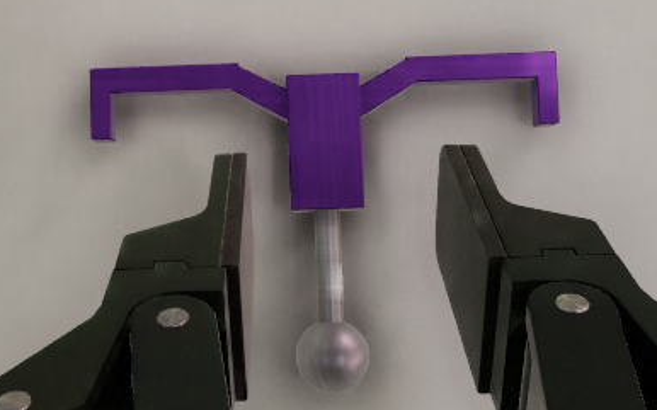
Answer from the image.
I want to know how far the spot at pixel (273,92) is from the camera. 189 mm
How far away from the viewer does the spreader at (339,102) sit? 188 mm
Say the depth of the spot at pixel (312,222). 196 mm
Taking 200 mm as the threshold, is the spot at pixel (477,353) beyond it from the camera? no
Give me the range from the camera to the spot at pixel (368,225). 197 mm
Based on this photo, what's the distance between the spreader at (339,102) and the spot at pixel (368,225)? 26 mm
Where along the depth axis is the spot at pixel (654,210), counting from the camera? 200 mm
